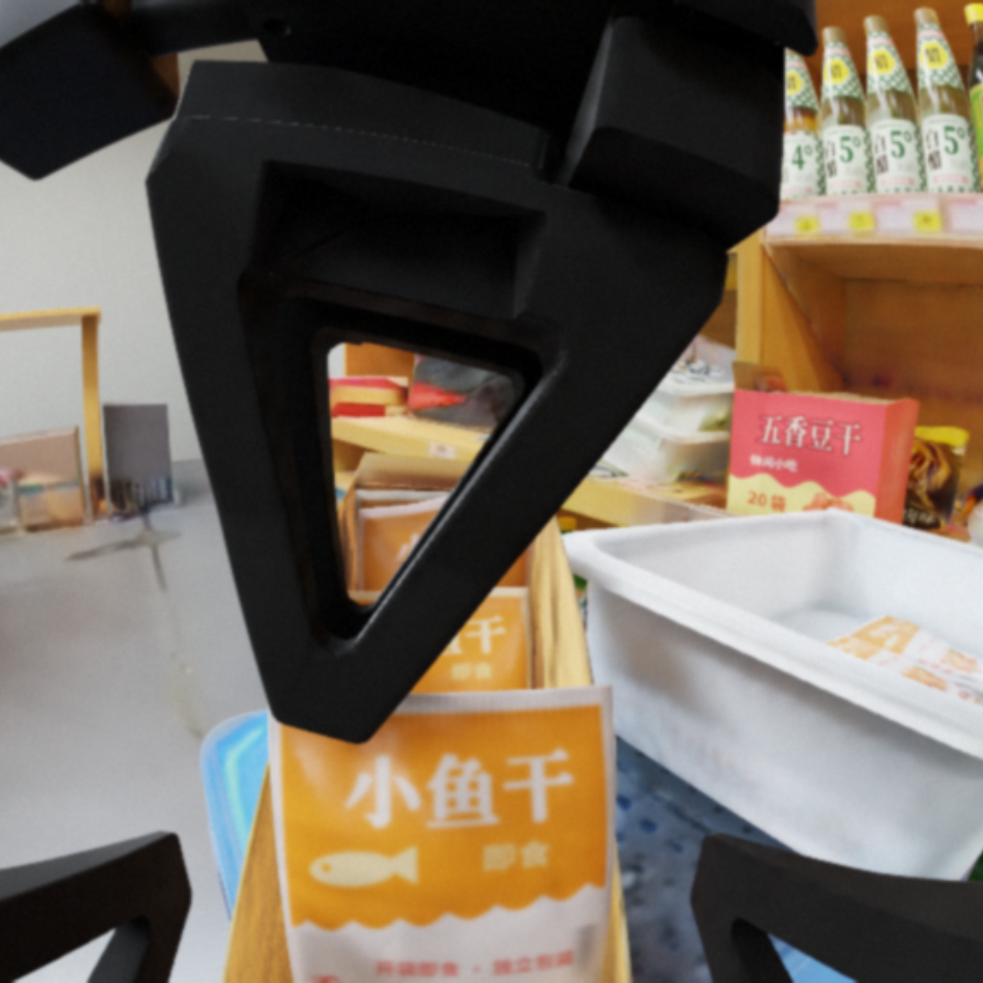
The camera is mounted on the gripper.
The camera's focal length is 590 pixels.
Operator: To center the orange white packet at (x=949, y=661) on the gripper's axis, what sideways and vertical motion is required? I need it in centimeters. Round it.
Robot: Right 32 centimeters / down 6 centimeters.
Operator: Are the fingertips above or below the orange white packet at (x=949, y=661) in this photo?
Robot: Below.
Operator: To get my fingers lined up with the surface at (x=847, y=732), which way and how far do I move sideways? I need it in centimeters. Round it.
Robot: Right 12 centimeters.
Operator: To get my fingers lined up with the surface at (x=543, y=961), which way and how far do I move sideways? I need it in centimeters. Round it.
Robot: Right 2 centimeters.
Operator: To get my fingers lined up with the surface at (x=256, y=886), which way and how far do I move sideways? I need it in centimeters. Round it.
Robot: Left 4 centimeters.
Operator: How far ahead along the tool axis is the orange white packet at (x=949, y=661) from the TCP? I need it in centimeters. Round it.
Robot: Approx. 19 centimeters.
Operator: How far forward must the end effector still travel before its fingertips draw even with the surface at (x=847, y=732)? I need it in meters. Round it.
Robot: Approx. 0.06 meters.
